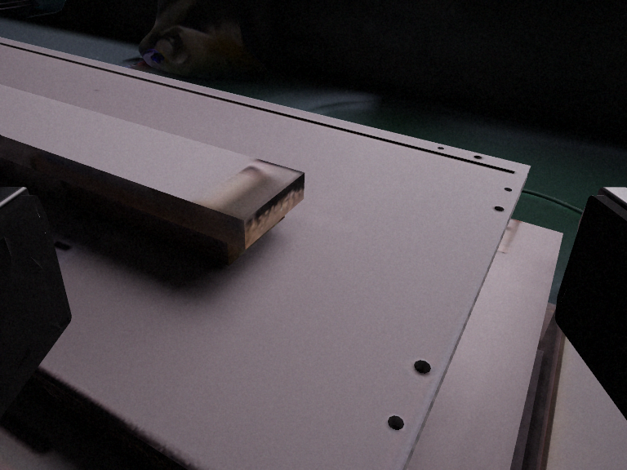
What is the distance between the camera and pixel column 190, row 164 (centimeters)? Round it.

28

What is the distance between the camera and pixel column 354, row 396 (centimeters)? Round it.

20

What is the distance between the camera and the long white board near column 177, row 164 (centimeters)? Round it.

28

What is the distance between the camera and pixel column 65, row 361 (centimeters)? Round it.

21

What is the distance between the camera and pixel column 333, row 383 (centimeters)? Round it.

20

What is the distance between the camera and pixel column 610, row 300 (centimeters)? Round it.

7

